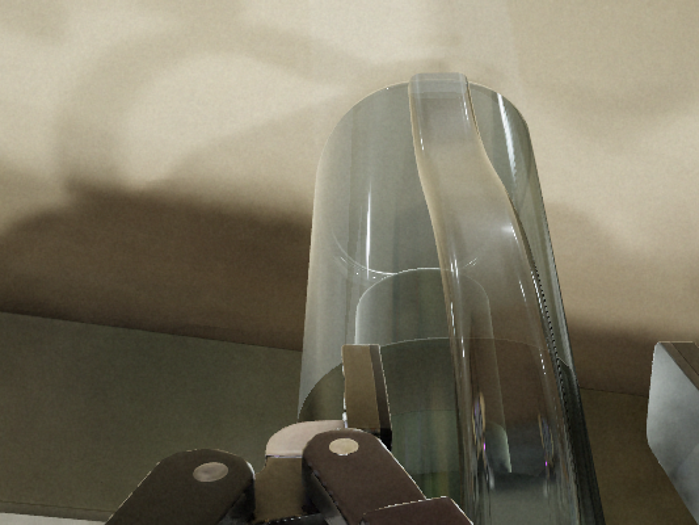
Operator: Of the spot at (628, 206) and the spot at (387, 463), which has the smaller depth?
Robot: the spot at (387, 463)
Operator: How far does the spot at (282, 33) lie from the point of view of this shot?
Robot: 32.3 centimeters
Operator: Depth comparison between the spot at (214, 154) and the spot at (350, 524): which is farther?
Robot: the spot at (214, 154)
